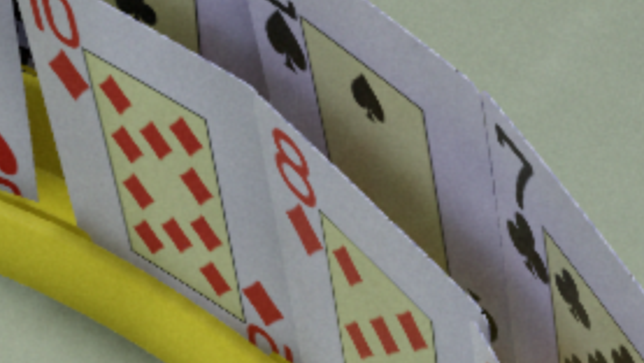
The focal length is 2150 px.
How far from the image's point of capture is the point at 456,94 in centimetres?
32.3

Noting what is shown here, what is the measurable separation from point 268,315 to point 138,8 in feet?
0.209

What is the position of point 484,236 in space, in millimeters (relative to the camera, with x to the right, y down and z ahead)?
(26, 9, 345)

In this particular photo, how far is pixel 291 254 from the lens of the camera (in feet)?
1.257

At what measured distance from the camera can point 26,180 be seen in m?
0.449

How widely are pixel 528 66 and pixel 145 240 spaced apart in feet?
0.381

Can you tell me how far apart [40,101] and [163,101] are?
6.5 cm

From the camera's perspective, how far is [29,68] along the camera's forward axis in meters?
0.445

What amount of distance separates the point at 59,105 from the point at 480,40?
0.128 m

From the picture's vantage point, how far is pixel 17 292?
0.461 meters

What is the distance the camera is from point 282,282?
1.300 feet

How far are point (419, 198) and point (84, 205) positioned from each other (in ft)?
0.333

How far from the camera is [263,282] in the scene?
0.402 metres

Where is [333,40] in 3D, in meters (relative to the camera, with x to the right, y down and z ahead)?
(0.002, -0.023, 0.351)

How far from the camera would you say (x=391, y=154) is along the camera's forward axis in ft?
1.175

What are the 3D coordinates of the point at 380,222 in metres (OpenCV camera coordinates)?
(0.009, 0.006, 0.338)

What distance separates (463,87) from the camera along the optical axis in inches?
12.59

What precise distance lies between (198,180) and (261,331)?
37mm
